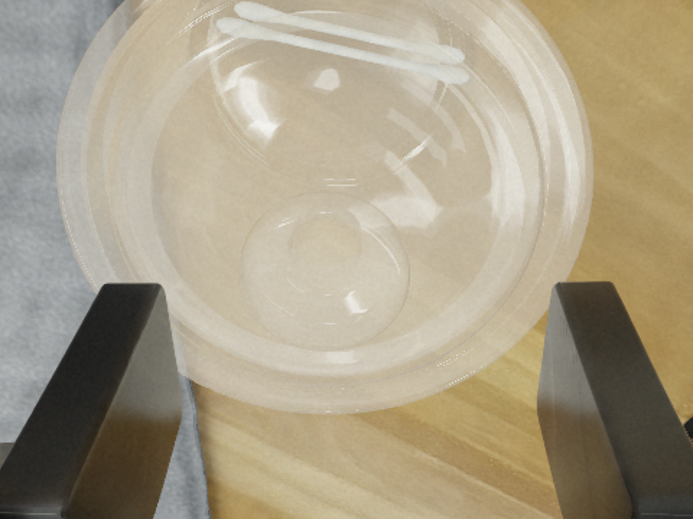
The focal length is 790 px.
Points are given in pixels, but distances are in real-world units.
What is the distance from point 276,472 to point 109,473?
0.774 ft

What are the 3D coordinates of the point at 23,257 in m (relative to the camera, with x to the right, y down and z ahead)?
(-0.100, -0.001, 0.250)

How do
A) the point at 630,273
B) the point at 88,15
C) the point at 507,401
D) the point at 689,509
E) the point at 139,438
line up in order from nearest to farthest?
the point at 689,509
the point at 139,438
the point at 88,15
the point at 630,273
the point at 507,401

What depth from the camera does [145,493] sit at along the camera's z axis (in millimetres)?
88

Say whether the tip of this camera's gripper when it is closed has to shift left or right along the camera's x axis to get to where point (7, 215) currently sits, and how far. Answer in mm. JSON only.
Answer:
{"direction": "left", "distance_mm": 104}

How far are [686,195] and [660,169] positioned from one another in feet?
0.044

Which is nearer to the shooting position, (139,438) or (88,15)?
(139,438)

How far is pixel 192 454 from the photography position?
0.290 metres

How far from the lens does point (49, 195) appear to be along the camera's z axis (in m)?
0.240

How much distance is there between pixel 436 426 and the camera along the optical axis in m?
0.293

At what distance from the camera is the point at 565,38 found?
8.81 inches

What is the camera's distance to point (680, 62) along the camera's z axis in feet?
0.745

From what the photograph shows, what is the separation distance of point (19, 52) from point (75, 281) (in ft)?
0.239

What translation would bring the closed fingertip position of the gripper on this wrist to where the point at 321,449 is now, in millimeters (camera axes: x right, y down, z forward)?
(-11, 61, 194)

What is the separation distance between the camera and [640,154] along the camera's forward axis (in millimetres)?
241

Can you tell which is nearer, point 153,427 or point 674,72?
point 153,427

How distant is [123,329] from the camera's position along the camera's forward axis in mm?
87

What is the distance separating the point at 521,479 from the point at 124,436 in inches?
9.93

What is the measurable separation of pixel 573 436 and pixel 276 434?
0.221m

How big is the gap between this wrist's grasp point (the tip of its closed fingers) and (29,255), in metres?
0.177

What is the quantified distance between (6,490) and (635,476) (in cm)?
5.3

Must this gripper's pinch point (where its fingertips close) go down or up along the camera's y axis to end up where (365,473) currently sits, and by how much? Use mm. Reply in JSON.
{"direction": "down", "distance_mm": 72}

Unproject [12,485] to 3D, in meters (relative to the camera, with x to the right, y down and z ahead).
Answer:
(-0.028, 0.019, 0.067)

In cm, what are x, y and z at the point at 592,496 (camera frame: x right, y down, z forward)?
(2.4, 2.3, 7.7)

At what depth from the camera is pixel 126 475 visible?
0.081 meters

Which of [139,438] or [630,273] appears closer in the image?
[139,438]

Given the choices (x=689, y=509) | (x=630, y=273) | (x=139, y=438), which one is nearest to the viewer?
(x=689, y=509)
